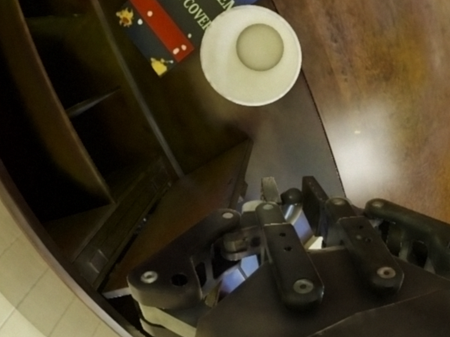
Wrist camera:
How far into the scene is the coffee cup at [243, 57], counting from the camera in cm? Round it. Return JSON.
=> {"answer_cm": 34}
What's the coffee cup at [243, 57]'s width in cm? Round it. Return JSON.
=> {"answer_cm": 9}
